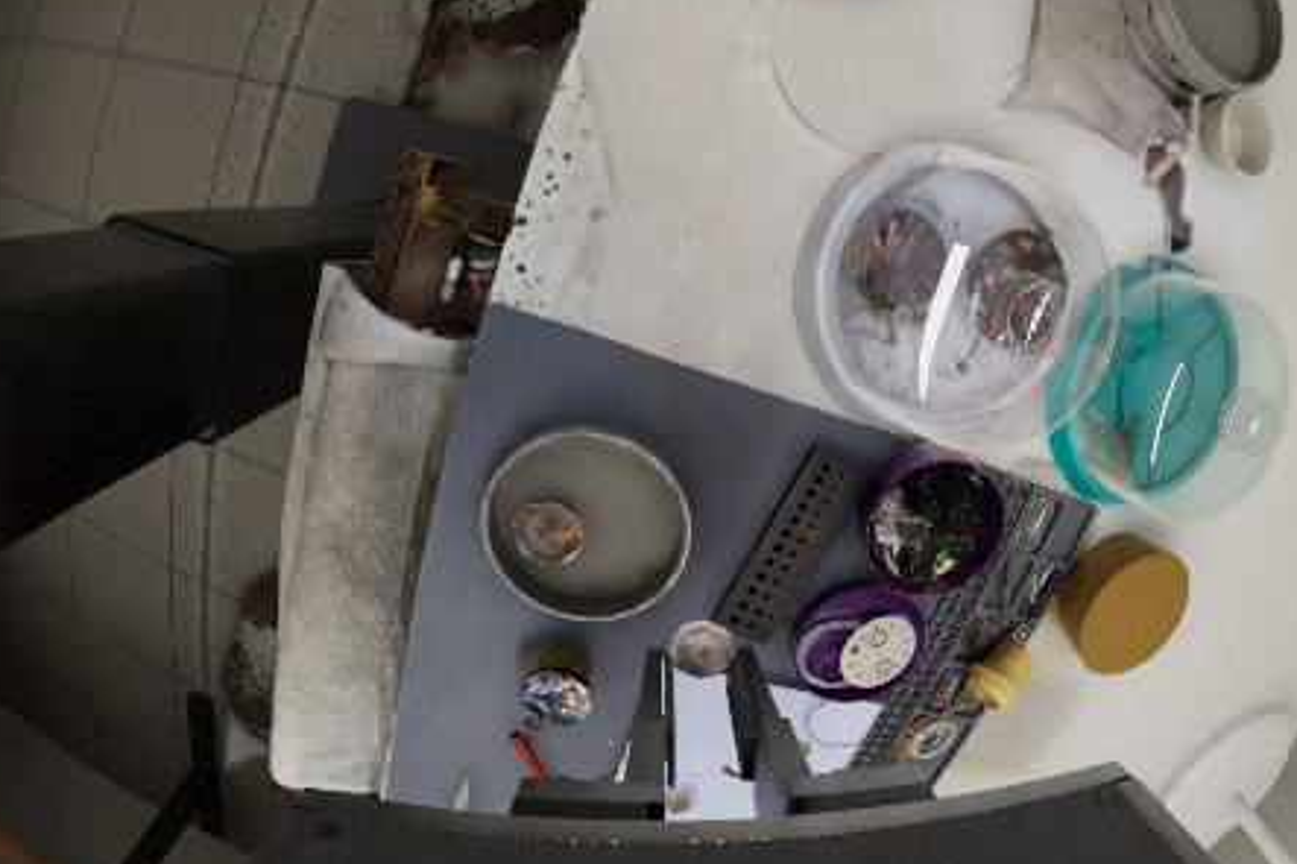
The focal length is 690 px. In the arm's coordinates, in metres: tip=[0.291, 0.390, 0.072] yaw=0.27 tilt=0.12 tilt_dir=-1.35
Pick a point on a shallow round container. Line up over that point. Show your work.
Shallow round container: at (607, 496)
Going straight down, the gripper lands at: (692, 577)
Error right in the image ≈ -0.030 m
Error up in the image ≈ 0.032 m
Image right, in the arm's axes = (cos(yaw), sin(yaw)) = (cos(0.27), sin(0.27)) = (0.964, 0.267)
Image up, in the arm's axes = (-sin(yaw), cos(yaw)) = (-0.267, 0.964)
Move = error right · image right + error up · image up = -0.030 · (0.964, 0.267) + 0.032 · (-0.267, 0.964) = (-0.037, 0.023) m
Target = tip + move = (0.291, 0.390) + (-0.037, 0.023) = (0.254, 0.413) m
Length of the move = √((-0.037)² + 0.023²) = 0.044 m
Already lined up (within 0.02 m)? 0.044 ≥ 0.02, so no
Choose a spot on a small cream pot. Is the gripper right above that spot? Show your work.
Small cream pot: at (1248, 144)
Going straight down, the gripper lands at: (692, 577)
Error right in the image ≈ 0.220 m
Error up in the image ≈ 0.169 m
Image right, in the arm's axes = (cos(yaw), sin(yaw)) = (cos(0.27), sin(0.27)) = (0.964, 0.267)
Image up, in the arm's axes = (-sin(yaw), cos(yaw)) = (-0.267, 0.964)
Move = error right · image right + error up · image up = 0.220 · (0.964, 0.267) + 0.169 · (-0.267, 0.964) = (0.167, 0.222) m
Target = tip + move = (0.291, 0.390) + (0.167, 0.222) = (0.458, 0.612) m
Length of the move = √(0.167² + 0.222²) = 0.278 m
Lined up (within 0.02 m)? 0.278 ≥ 0.02, so no
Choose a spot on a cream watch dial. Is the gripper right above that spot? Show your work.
Cream watch dial: at (888, 642)
Going straight down, the gripper lands at: (692, 577)
Error right in the image ≈ 0.075 m
Error up in the image ≈ -0.027 m
Image right, in the arm's axes = (cos(yaw), sin(yaw)) = (cos(0.27), sin(0.27)) = (0.964, 0.267)
Image up, in the arm's axes = (-sin(yaw), cos(yaw)) = (-0.267, 0.964)
Move = error right · image right + error up · image up = 0.075 · (0.964, 0.267) + (-0.027) · (-0.267, 0.964) = (0.080, -0.006) m
Target = tip + move = (0.291, 0.390) + (0.080, -0.006) = (0.371, 0.384) m
Length of the move = √(0.080² + (-0.006)²) = 0.080 m
Lined up (within 0.02 m)? 0.080 ≥ 0.02, so no
